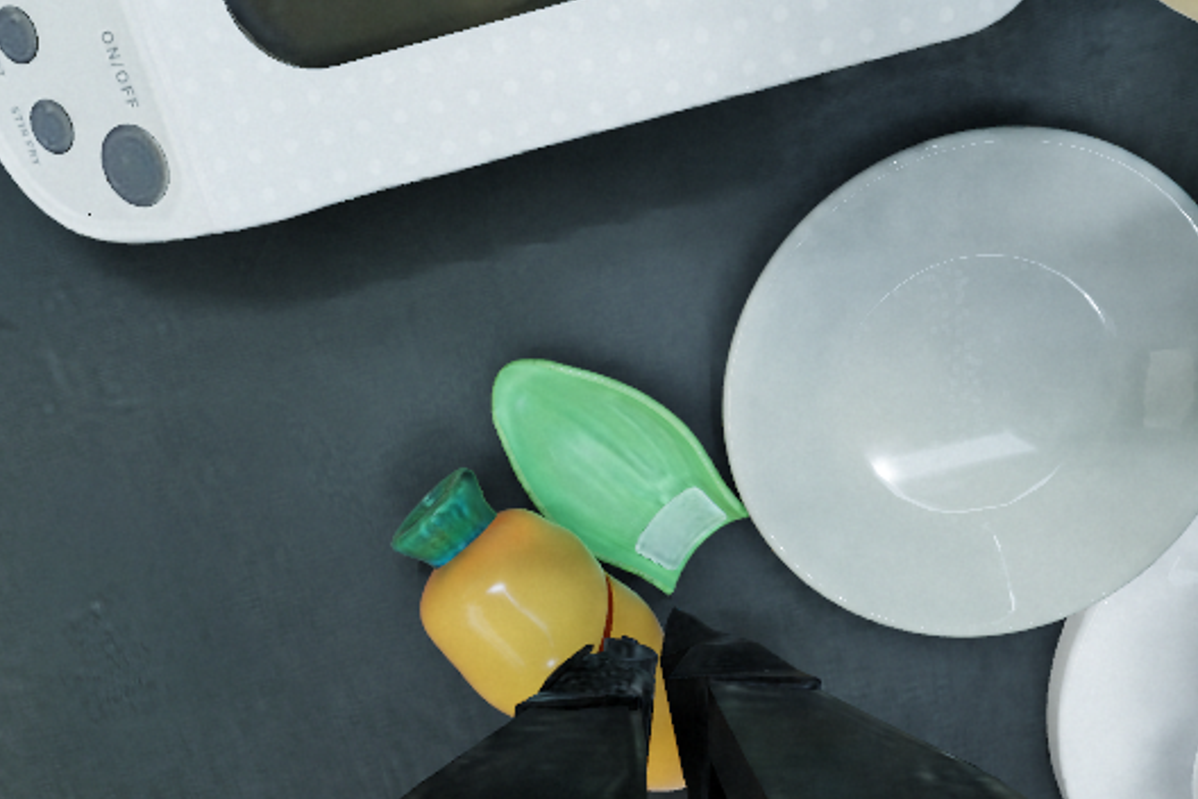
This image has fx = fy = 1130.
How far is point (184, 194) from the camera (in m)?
0.189
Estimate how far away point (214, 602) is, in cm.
25.3
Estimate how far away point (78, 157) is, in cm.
19.3
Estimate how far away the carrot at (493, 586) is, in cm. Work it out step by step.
Real size ~ 3.4 cm
Edge pixels: (430, 637), (565, 529)
Size in pixels = sqrt((565 - 430)**2 + (637 - 529)**2) = 173 px
Distance = focal length * real size / size in pixels = 1130 * 3.4 / 173 = 22.2 cm
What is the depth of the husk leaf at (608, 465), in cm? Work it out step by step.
Real size ~ 5.6 cm
Edge pixels: (506, 363), (694, 551)
Size in pixels = sqrt((694 - 506)**2 + (551 - 363)**2) = 266 px
Distance = focal length * real size / size in pixels = 1130 * 5.6 / 266 = 23.8 cm
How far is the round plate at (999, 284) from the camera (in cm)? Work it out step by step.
Real size ~ 10.0 cm
Edge pixels: (796, 574), (1181, 188)
Size in pixels = sqrt((1181 - 796)**2 + (574 - 188)**2) = 545 px
Distance = focal length * real size / size in pixels = 1130 * 10.0 / 545 = 20.7 cm
